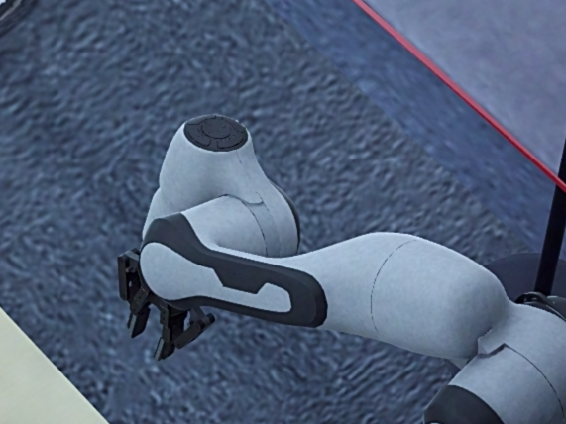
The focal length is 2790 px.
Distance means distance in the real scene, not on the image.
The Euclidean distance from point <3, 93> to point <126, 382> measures 0.6 meters.
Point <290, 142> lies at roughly 4.6 meters from the camera.
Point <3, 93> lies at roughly 4.6 meters from the camera.
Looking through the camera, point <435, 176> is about 4.5 meters away.
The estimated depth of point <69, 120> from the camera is 4.6 meters.
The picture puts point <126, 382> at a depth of 4.3 meters.
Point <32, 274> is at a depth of 4.4 meters.
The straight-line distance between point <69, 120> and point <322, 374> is 0.6 meters.
